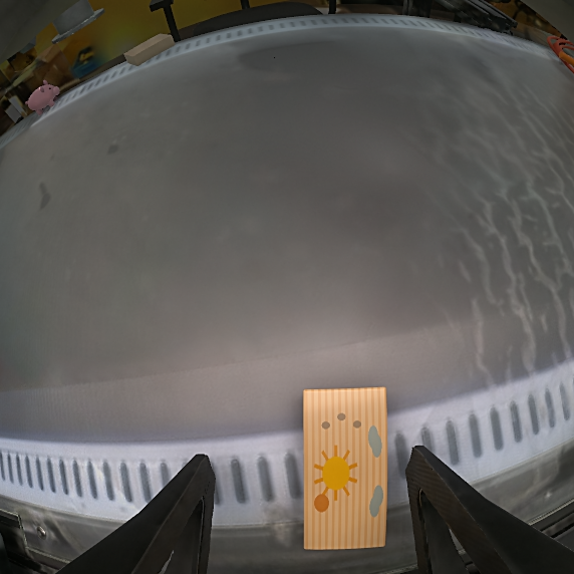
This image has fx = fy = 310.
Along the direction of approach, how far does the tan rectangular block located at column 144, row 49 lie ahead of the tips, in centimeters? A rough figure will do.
24 cm
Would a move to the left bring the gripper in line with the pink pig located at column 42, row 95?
yes
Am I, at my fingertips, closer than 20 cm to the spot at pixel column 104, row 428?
yes
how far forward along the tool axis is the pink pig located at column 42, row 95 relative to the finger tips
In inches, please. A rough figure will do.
9 in
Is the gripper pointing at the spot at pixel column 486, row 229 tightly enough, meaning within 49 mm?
no
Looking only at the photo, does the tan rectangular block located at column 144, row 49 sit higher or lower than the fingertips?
higher
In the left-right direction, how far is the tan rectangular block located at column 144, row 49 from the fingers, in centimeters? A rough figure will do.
16 cm left
